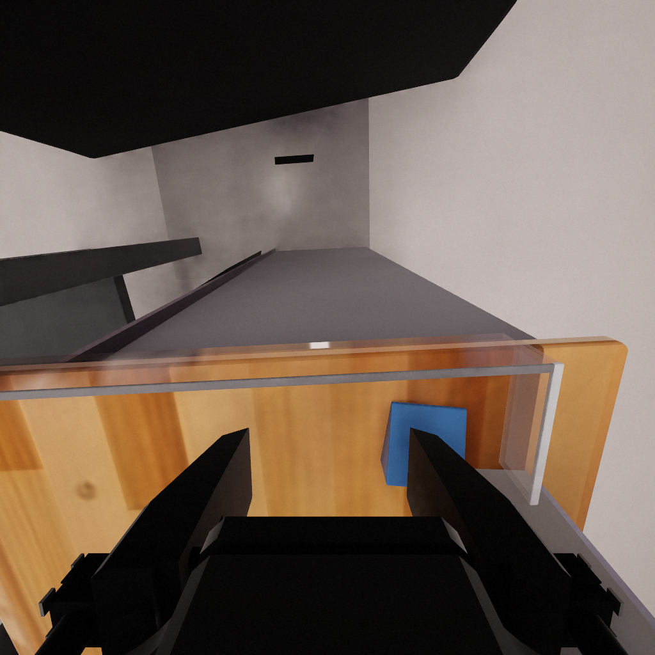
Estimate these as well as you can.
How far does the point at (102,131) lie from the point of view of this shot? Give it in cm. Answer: 59 cm
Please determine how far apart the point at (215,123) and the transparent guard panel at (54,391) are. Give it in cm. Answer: 72 cm
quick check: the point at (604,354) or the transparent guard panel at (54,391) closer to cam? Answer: the transparent guard panel at (54,391)
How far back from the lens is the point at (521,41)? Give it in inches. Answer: 27 in
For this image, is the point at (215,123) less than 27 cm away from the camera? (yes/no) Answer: no
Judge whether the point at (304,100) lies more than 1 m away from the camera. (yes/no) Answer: no
